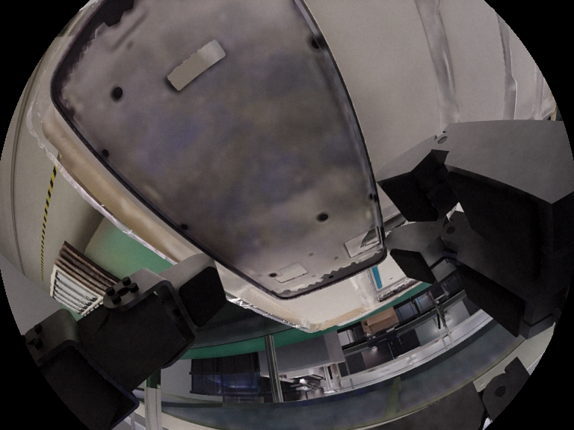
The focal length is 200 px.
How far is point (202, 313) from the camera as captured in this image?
0.240 ft

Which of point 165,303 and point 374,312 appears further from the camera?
point 374,312

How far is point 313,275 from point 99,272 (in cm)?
68.9

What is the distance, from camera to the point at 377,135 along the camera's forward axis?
0.284 feet

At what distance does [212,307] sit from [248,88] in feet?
0.278

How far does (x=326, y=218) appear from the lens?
0.081 metres

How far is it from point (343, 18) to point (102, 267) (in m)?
0.769

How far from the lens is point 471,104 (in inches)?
2.98

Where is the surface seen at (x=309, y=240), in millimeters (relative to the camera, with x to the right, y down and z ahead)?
(10, 12, 89)

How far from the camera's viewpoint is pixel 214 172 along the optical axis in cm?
5.9

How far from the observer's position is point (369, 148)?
0.091m

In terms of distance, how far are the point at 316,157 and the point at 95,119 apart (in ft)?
0.242

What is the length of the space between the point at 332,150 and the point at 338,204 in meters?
0.024

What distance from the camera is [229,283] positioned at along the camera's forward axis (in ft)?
0.467

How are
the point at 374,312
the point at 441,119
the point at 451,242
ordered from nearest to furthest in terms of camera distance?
the point at 451,242, the point at 441,119, the point at 374,312

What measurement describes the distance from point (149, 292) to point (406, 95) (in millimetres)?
136

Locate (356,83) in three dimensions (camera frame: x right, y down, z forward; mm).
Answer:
(29, -55, 68)

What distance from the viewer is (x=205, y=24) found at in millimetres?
30

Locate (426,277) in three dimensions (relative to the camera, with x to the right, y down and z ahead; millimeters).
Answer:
(60, 27, 69)

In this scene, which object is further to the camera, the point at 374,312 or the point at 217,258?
the point at 374,312

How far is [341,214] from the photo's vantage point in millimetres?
81

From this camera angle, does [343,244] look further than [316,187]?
Yes

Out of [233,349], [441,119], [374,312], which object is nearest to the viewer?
[441,119]
